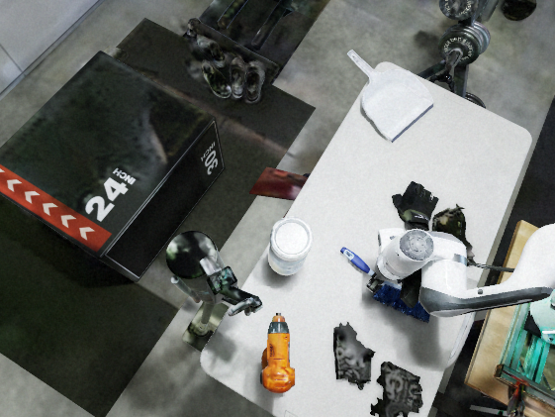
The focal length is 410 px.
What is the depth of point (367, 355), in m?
1.12
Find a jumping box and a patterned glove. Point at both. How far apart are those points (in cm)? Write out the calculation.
Jumping box: pixel (111, 167), depth ≈ 167.9 cm
Patterned glove: pixel (349, 359), depth ≈ 111.6 cm
Difference across the image ≈ 105.4 cm
Depth difference = 167.9 - 111.6 = 56.3 cm
Total distance = sqrt(difference across the image^2 + depth difference^2) = sqrt(105.4^2 + 56.3^2) = 119.5 cm
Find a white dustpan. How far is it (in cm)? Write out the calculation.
Location: (390, 93)
Edge pixels: (351, 50), (414, 122)
Size in the image = sqrt((414 - 351)^2 + (122 - 50)^2) = 96 px
Real size ≈ 33.5 cm
Depth = focal length * real size / size in the image = 410 * 33.5 / 96 = 143.1 cm
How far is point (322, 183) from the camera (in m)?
1.32
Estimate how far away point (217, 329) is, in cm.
113.6
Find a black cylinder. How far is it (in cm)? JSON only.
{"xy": [195, 279], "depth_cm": 89.3}
